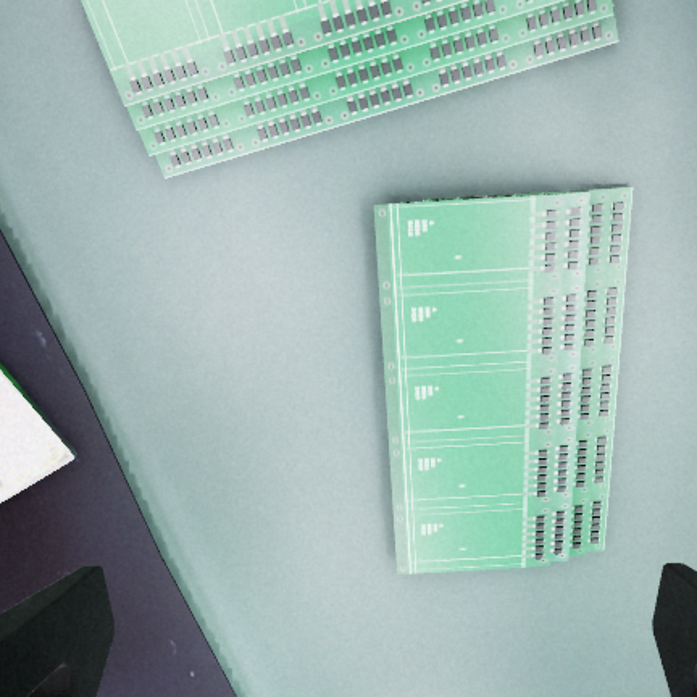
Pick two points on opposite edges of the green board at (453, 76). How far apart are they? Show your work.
True span ≈ 19.3 cm
Opposite edges: (161, 169), (616, 25)
Span in pixels = √((616 - 161)² + (169 - 25)²) = 477 px
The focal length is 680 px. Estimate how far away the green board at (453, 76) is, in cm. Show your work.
Distance from the camera = focal length · true span / span in pixels = 680 · 19.3 / 477 = 27.5 cm
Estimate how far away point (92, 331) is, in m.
0.316
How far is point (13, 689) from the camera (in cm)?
8.3
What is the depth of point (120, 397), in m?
0.330
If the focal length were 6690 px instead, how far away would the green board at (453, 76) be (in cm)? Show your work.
Distance from the camera = focal length · true span / span in pixels = 6690 · 19.3 / 477 = 270.7 cm
